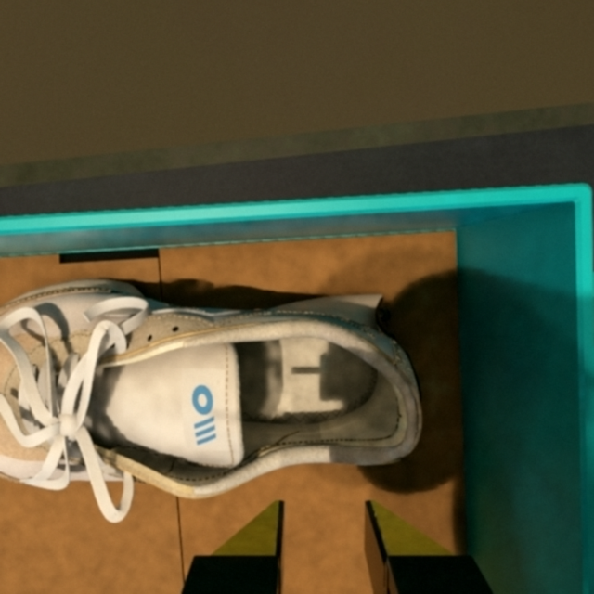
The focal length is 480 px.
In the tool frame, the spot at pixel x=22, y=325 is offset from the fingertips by 15.9 cm left, 4.3 cm up and 11.6 cm forward.
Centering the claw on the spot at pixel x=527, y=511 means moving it 11.1 cm right and 4.8 cm down.
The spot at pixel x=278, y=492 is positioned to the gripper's left.
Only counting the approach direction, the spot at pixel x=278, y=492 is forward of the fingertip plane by 17.0 cm.
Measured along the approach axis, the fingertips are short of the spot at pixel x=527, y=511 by 8.5 cm.
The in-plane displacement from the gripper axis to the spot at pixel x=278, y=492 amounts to 1.9 cm left and 8.1 cm down.
